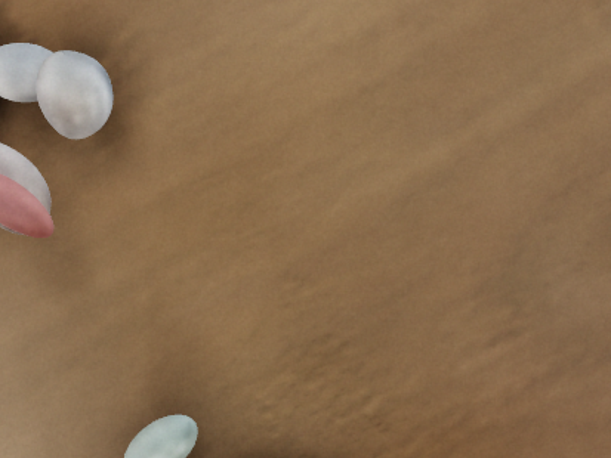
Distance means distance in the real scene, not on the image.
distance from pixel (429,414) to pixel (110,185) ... 0.071 m
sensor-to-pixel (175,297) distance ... 0.153 m
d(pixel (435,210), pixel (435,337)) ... 0.023 m
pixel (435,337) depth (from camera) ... 0.154 m
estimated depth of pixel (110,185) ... 0.151 m
